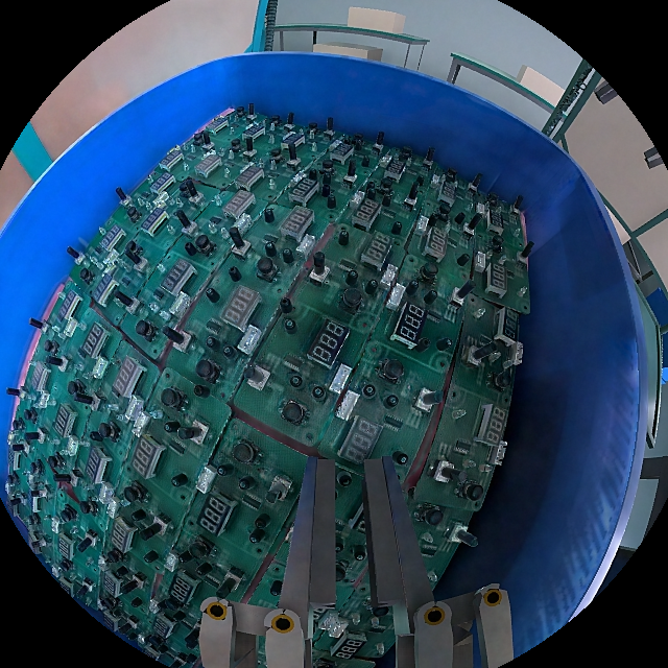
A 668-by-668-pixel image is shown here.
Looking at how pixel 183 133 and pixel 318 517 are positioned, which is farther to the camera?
pixel 183 133

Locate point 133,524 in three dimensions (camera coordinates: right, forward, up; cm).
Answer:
(-13.0, 9.6, -12.3)

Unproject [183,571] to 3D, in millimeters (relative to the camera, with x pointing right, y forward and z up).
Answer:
(-91, 87, -144)

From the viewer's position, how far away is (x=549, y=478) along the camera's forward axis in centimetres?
8.2

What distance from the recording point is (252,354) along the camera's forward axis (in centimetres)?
13.9

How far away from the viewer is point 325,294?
15.2cm

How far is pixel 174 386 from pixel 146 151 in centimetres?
24.0

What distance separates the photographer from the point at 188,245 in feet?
0.492

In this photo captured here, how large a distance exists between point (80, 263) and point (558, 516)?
14.77 inches

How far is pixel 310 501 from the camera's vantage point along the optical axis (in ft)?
0.261

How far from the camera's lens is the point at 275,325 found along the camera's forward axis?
0.476 ft

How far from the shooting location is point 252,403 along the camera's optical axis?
0.131 m

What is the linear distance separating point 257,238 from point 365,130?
0.180m

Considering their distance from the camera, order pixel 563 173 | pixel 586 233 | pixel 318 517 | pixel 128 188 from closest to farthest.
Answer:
pixel 318 517
pixel 586 233
pixel 563 173
pixel 128 188

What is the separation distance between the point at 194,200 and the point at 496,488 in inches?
11.68

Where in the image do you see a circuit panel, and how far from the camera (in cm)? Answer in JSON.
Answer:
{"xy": [275, 176], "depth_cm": 18.7}

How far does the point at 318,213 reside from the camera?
176 millimetres

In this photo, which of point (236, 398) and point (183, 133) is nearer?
point (236, 398)
